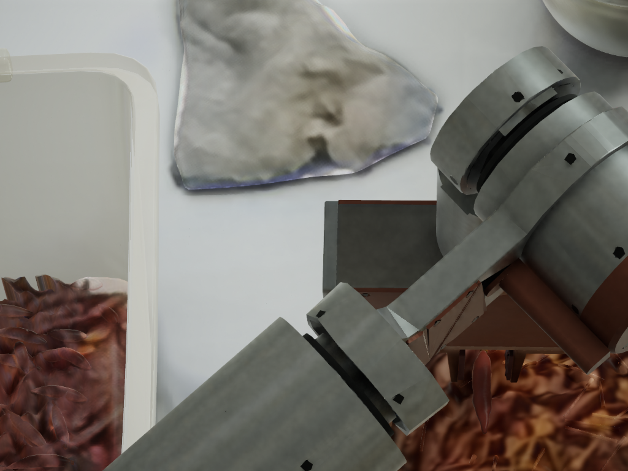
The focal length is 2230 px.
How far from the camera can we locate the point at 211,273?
128.1 cm

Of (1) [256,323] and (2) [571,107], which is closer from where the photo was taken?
(2) [571,107]

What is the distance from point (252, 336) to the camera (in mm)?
1254

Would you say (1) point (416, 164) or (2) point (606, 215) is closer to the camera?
(2) point (606, 215)

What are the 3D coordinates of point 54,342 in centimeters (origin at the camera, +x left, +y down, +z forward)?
(13.7, 5.7, 118.1)

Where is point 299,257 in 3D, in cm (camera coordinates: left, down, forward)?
(0.8, 1.3, 128.6)

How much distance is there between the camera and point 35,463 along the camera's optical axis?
1.117 meters

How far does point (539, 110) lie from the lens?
0.832 m

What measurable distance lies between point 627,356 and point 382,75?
266 mm

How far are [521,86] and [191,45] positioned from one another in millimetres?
567

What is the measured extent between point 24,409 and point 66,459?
0.160ft

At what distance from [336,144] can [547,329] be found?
1.648 feet

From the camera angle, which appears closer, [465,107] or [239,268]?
[465,107]

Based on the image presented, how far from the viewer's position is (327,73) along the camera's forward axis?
4.373 ft

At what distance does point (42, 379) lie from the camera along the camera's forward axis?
3.816 feet

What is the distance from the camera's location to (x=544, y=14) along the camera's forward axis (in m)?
1.390

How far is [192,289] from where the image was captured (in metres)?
1.275
